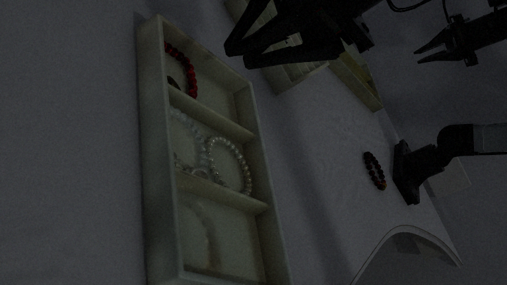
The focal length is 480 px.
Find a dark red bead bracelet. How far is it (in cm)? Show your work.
Location: (368, 158)
Endpoints: (365, 151), (384, 189)
Apparent size = sqrt((384 - 365)^2 + (189 - 151)^2) = 42 px
True size ≈ 7.2 cm
Depth = focal length * true size / apparent size = 480 * 7.2 / 42 = 82.3 cm
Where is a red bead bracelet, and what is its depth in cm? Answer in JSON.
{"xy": [180, 55], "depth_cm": 43.3}
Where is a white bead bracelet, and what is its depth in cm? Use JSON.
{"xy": [238, 155], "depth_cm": 44.6}
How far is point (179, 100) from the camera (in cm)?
39.2
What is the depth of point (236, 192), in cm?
38.7
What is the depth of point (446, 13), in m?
0.99
